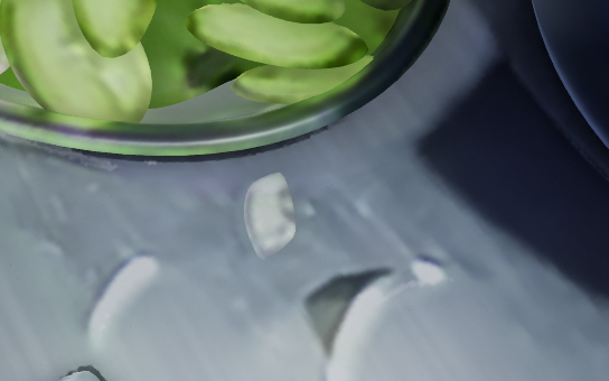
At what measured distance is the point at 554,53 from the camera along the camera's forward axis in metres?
0.181

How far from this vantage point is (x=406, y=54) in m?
0.168

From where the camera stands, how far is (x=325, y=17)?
0.165 meters

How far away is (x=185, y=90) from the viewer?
0.564ft

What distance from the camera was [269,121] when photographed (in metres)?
0.161

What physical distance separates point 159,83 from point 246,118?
0.021 metres

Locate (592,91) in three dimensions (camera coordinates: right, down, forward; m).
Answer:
(0.055, -0.019, 0.170)

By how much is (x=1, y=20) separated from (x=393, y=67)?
0.241 feet

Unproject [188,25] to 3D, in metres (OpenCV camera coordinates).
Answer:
(-0.022, -0.031, 0.163)

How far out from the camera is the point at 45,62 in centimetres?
16.1

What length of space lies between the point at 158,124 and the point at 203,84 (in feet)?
0.050

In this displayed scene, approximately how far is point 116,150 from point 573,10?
8.6 centimetres

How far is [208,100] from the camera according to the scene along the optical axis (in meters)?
0.191

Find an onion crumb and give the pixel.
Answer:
(272,194)

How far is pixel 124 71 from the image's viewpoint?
16.2 centimetres
